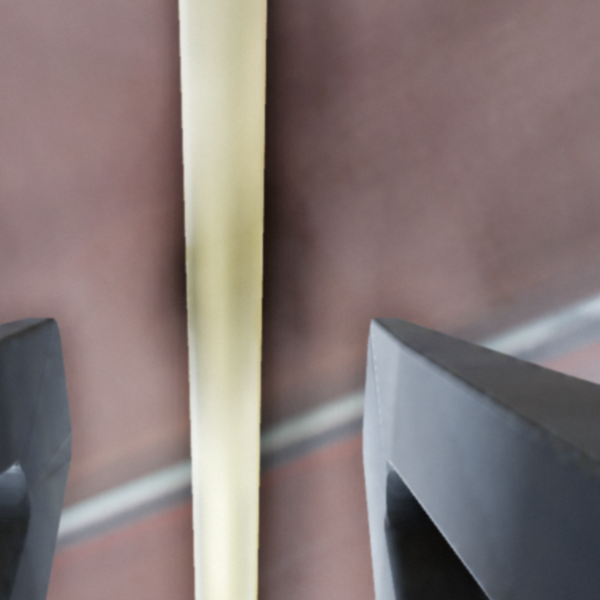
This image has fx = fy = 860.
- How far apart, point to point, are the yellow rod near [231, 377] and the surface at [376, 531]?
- approximately 2.0 cm
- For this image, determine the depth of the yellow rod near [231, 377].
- approximately 8.2 cm
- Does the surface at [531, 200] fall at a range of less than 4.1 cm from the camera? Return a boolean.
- false
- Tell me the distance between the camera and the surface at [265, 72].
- approximately 7.1 cm
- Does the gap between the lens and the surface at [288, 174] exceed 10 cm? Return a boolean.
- false
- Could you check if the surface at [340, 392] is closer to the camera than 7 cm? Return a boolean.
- false
